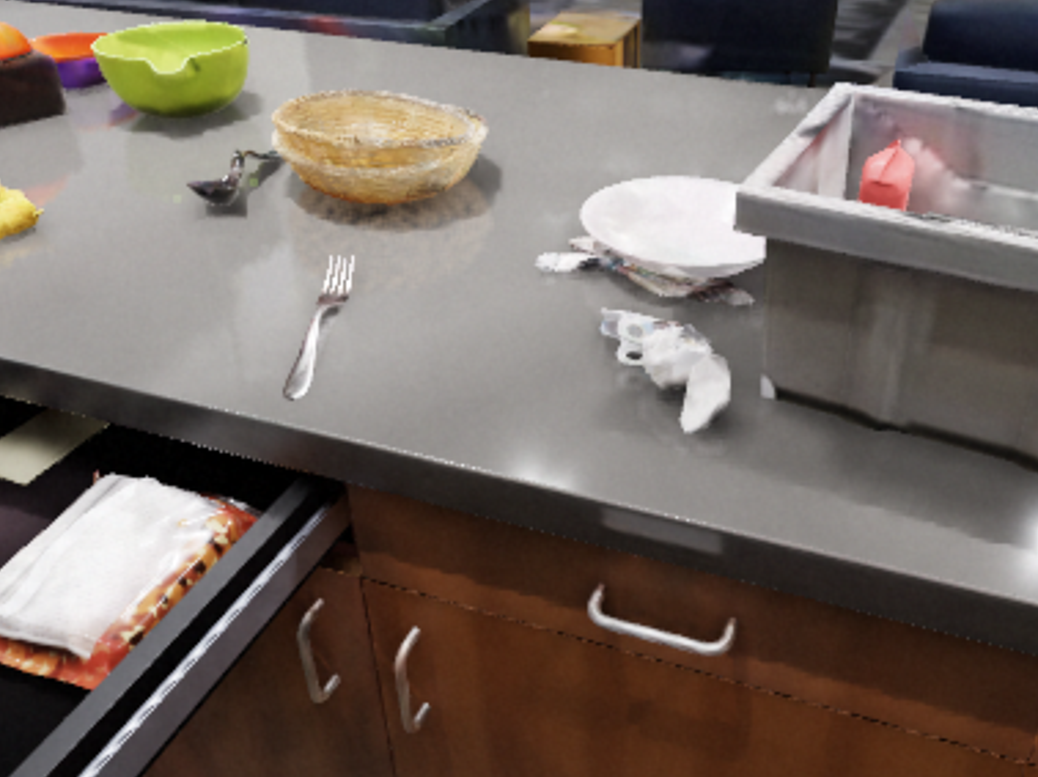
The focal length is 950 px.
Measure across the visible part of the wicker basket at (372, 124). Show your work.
True span ≈ 20.1 cm
Opposite edges: (277, 130), (474, 130)
Apparent span = 474 - 277 = 197 px
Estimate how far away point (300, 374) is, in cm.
72.9
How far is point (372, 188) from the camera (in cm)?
96.8
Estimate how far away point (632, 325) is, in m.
0.755
